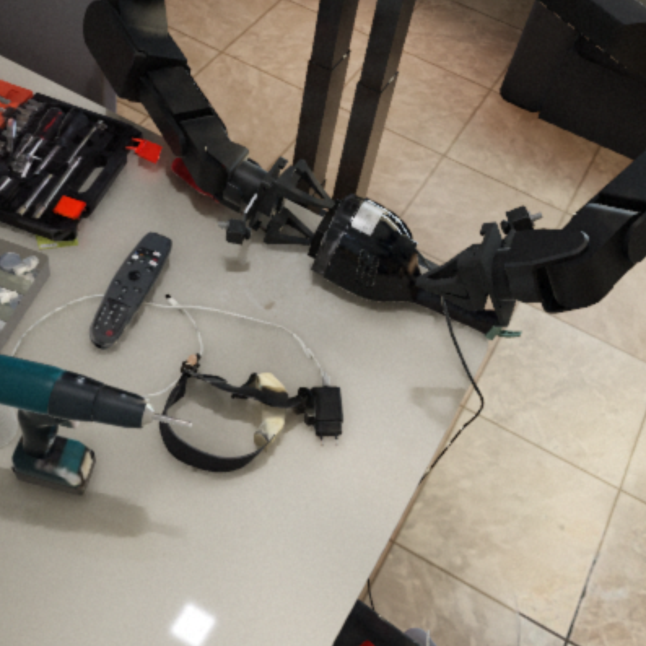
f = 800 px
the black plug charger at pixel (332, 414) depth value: 103.7 centimetres
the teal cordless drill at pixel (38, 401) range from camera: 78.1 centimetres
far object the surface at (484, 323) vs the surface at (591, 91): The surface at (591, 91)
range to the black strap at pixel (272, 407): 101.1 centimetres
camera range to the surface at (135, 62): 121.2 centimetres
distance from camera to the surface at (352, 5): 133.6 centimetres
